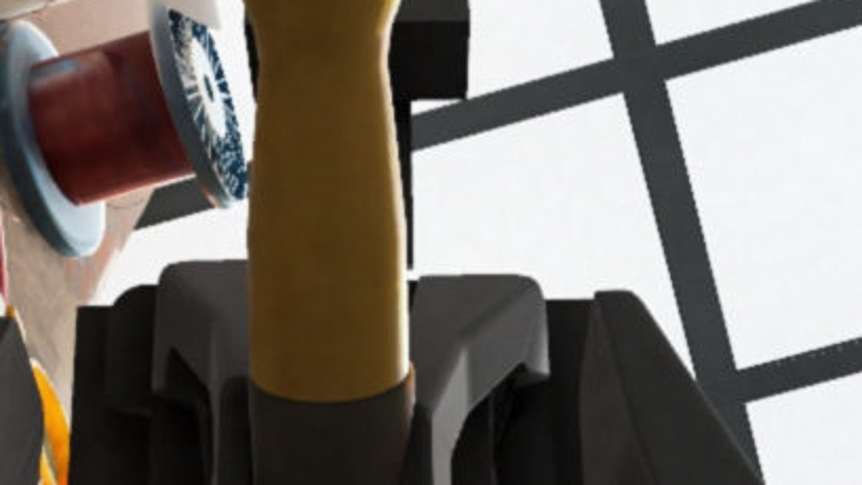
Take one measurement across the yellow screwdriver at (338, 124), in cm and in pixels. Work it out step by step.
Actual size ≈ 1.4 cm
Edges: (255, 126), (394, 123)
Size in pixels = √((394 − 255)² + (126 − 123)²) = 139 px
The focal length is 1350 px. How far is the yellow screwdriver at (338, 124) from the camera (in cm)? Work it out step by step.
Distance = focal length × actual size / size in pixels = 1350 × 1.4 / 139 = 13.6 cm
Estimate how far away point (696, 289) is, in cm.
192.4
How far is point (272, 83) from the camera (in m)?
0.134
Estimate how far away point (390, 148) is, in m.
0.138
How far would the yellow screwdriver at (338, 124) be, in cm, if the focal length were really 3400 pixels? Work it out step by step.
Distance = focal length × actual size / size in pixels = 3400 × 1.4 / 139 = 34.2 cm
